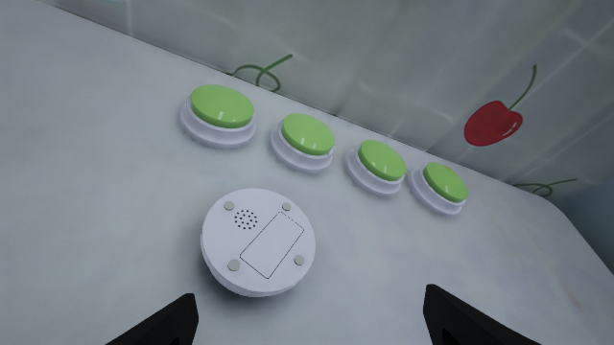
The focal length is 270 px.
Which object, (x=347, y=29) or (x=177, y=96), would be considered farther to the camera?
(x=347, y=29)

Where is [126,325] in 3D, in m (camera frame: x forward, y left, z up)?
(0.172, 0.116, -0.098)

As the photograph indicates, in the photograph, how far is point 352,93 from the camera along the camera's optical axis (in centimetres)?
43.5

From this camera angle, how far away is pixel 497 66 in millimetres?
392

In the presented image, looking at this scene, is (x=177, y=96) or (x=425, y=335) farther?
(x=177, y=96)

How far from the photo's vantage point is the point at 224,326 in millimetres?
193

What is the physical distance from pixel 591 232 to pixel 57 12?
0.973m

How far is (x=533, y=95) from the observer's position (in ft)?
1.406

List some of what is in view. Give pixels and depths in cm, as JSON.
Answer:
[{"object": "green button", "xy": [232, 114], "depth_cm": 29.5}, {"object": "round button", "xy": [272, 259], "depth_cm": 19.5}]

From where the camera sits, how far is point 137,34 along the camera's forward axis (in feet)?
1.274

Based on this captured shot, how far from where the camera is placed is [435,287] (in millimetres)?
97

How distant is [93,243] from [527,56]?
54.3 cm

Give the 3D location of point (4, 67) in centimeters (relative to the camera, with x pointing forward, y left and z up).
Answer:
(26.9, 30.1, 10.5)

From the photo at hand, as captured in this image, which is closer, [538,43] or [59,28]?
[59,28]

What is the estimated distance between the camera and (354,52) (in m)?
0.390

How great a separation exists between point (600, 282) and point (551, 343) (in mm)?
235

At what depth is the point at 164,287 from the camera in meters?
0.194

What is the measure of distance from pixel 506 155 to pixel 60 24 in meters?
0.731
